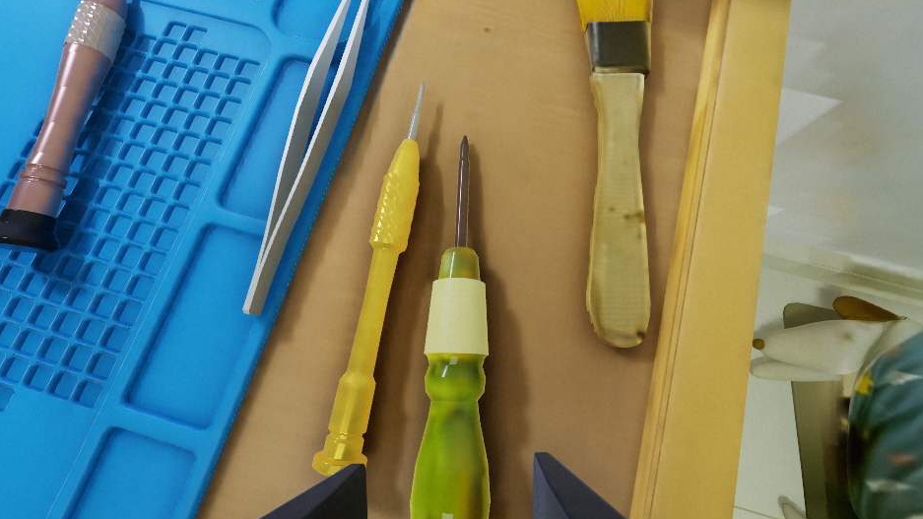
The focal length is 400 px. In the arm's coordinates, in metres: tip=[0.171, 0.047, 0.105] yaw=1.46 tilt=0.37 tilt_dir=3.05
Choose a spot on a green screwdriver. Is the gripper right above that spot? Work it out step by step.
Green screwdriver: pixel (448, 479)
Where the gripper would land: (454, 470)
Gap right in the image ≈ -0.002 m
Gap up in the image ≈ -0.001 m
Image right, in the arm's axes = (cos(yaw), sin(yaw)) = (cos(1.46), sin(1.46)) = (0.111, 0.994)
Image up, in the arm's axes = (-sin(yaw), cos(yaw)) = (-0.994, 0.111)
Move = gap right * image right + gap up * image up = -0.002 * (0.111, 0.994) + (-0.001) * (-0.994, 0.111) = (0.001, -0.002) m
Goal = tip + move = (0.171, 0.047) + (0.001, -0.002) = (0.172, 0.045) m
Length of the move = sqrt(0.001^2 + (-0.002)^2) = 0.002 m
Lined up (within 0.02 m)? 0.002 < 0.02, so yes
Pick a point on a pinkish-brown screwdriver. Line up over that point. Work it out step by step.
Pinkish-brown screwdriver: pixel (107, 7)
Where the gripper would land: (454, 470)
Gap right in the image ≈ -0.118 m
Gap up in the image ≈ 0.135 m
Image right, in the arm's axes = (cos(yaw), sin(yaw)) = (cos(1.46), sin(1.46)) = (0.111, 0.994)
Image up, in the arm's axes = (-sin(yaw), cos(yaw)) = (-0.994, 0.111)
Move = gap right * image right + gap up * image up = -0.118 * (0.111, 0.994) + 0.135 * (-0.994, 0.111) = (-0.147, -0.102) m
Goal = tip + move = (0.171, 0.047) + (-0.147, -0.102) = (0.024, -0.055) m
Length of the move = sqrt((-0.147)^2 + (-0.102)^2) = 0.179 m
Lined up before the move (within 0.02 m)? 0.179 >= 0.02, so no
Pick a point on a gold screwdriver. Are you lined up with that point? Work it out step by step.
Gold screwdriver: pixel (392, 206)
Where the gripper would land: (454, 470)
Gap right in the image ≈ -0.019 m
Gap up in the image ≈ 0.065 m
Image right, in the arm's axes = (cos(yaw), sin(yaw)) = (cos(1.46), sin(1.46)) = (0.111, 0.994)
Image up, in the arm's axes = (-sin(yaw), cos(yaw)) = (-0.994, 0.111)
Move = gap right * image right + gap up * image up = -0.019 * (0.111, 0.994) + 0.065 * (-0.994, 0.111) = (-0.067, -0.012) m
Goal = tip + move = (0.171, 0.047) + (-0.067, -0.012) = (0.104, 0.035) m
Length of the move = sqrt((-0.067)^2 + (-0.012)^2) = 0.068 m
Lined up (within 0.02 m)? 0.068 >= 0.02, so no
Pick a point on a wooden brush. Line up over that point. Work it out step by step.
Wooden brush: pixel (621, 213)
Where the gripper would land: (454, 470)
Gap right in the image ≈ 0.047 m
Gap up in the image ≈ 0.066 m
Image right, in the arm's axes = (cos(yaw), sin(yaw)) = (cos(1.46), sin(1.46)) = (0.111, 0.994)
Image up, in the arm's axes = (-sin(yaw), cos(yaw)) = (-0.994, 0.111)
Move = gap right * image right + gap up * image up = 0.047 * (0.111, 0.994) + 0.066 * (-0.994, 0.111) = (-0.060, 0.054) m
Goal = tip + move = (0.171, 0.047) + (-0.060, 0.054) = (0.111, 0.101) m
Length of the move = sqrt((-0.060)^2 + 0.054^2) = 0.081 m
Lined up before the move (within 0.02 m)? 0.081 >= 0.02, so no
